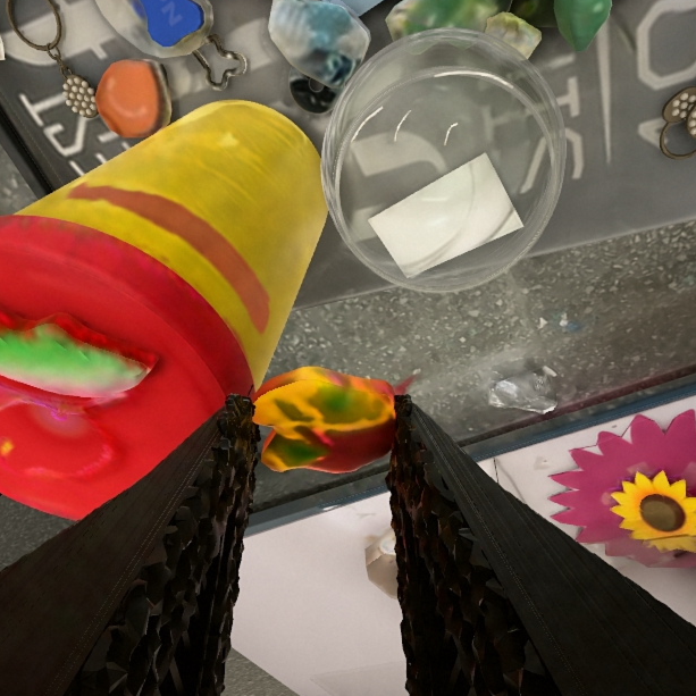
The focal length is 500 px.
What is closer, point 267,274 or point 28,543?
point 267,274

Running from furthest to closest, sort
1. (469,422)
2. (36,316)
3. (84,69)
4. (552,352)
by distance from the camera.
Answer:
(469,422) > (552,352) > (84,69) > (36,316)

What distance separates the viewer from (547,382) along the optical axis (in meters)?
0.725

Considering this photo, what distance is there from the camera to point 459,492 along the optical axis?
2.48 inches

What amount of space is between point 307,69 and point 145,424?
0.495ft

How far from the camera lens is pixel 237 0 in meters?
0.202

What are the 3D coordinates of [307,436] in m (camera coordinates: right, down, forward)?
(-0.008, 0.017, 0.096)

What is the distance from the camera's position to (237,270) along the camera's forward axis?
132 millimetres

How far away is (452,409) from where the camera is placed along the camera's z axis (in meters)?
0.807

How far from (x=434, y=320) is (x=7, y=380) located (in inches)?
25.12

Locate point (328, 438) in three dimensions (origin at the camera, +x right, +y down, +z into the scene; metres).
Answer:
(-0.004, 0.017, 0.095)

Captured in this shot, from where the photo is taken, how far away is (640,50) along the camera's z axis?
198 millimetres

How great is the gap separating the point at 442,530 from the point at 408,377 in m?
0.724

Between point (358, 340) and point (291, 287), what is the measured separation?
1.900 ft

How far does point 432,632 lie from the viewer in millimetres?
78

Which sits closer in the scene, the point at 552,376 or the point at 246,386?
the point at 246,386

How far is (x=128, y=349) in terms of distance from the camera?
0.333ft
